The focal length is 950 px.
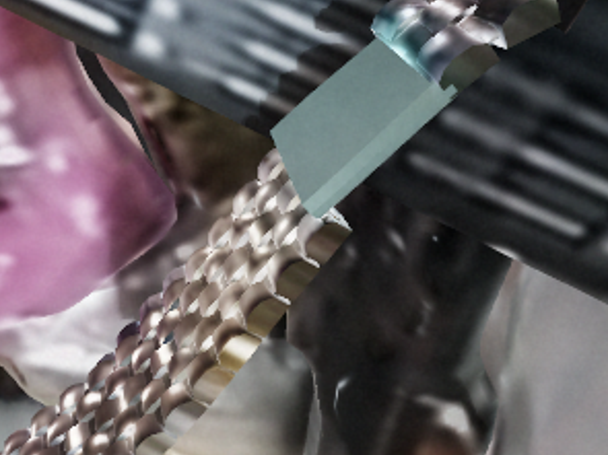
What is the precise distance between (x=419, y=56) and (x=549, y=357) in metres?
0.094

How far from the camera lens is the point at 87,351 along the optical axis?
0.182 m

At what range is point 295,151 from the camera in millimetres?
100

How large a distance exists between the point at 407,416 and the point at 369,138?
0.319 ft

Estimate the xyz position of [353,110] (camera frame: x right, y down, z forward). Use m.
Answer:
(0.005, -0.012, 0.097)

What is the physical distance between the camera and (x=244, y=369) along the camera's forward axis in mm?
186

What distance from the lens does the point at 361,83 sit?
0.325 ft

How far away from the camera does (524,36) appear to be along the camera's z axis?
0.092 metres

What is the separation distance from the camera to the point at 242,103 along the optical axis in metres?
0.135

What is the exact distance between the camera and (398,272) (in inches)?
6.25

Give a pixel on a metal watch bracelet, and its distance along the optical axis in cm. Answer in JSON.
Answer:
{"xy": [157, 408], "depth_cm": 10.7}

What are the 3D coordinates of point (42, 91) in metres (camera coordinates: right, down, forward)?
(-0.042, -0.022, 0.150)

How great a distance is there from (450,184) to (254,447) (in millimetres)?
81

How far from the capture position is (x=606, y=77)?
0.124m

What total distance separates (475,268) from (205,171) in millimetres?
50
